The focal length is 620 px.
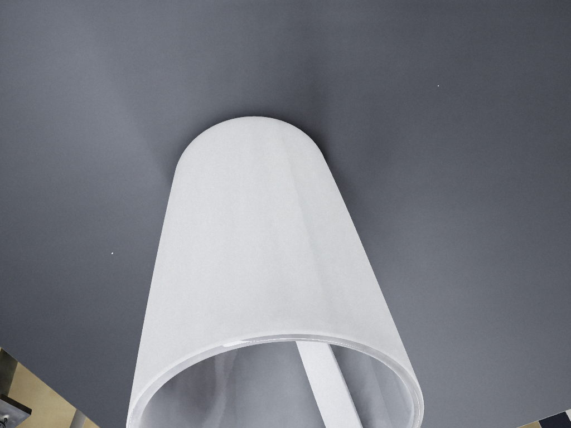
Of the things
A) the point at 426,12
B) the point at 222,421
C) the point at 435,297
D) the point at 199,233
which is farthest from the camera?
the point at 435,297

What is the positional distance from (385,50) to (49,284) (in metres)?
0.192

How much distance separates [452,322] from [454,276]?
0.036 metres

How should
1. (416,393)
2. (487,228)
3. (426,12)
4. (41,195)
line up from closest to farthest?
1. (416,393)
2. (426,12)
3. (41,195)
4. (487,228)

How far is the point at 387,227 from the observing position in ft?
0.992

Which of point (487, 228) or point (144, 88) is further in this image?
point (487, 228)

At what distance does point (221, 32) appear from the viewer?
235 millimetres

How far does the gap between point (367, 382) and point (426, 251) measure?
118mm

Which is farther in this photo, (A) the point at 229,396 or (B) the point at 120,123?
(B) the point at 120,123

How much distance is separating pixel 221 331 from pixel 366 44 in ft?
0.459

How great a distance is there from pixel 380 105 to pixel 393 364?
0.430 feet

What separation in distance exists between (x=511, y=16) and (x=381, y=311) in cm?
13.9

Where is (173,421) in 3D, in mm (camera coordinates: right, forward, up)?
(-37, 203, -68)

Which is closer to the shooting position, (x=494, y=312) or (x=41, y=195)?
(x=41, y=195)

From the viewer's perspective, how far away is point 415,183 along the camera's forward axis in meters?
0.288

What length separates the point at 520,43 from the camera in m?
0.251

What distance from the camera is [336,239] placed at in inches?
7.67

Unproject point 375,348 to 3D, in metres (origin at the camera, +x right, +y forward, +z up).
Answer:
(0.023, 0.159, -0.035)

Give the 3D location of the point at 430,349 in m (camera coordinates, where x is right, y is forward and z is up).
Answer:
(0.084, 0.361, -0.079)

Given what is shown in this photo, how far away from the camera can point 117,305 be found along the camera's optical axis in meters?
0.315

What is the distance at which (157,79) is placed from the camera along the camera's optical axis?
24.4cm

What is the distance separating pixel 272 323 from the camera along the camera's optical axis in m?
0.154

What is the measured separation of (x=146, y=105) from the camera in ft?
0.821
